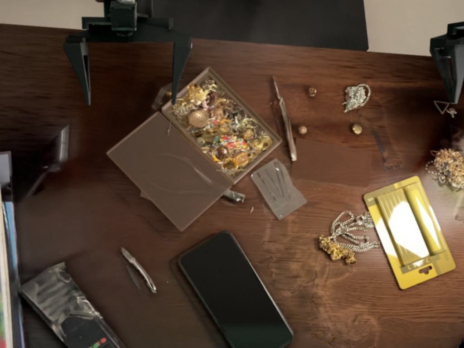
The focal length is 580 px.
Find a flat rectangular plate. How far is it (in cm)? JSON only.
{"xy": [307, 166], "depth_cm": 79.4}
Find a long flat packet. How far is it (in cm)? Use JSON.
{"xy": [63, 311], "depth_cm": 71.0}
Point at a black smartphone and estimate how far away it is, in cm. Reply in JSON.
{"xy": [254, 322], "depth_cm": 74.3}
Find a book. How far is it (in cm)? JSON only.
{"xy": [11, 339], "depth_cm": 67.4}
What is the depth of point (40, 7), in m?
1.590
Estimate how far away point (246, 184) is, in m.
0.784
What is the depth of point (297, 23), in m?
1.406
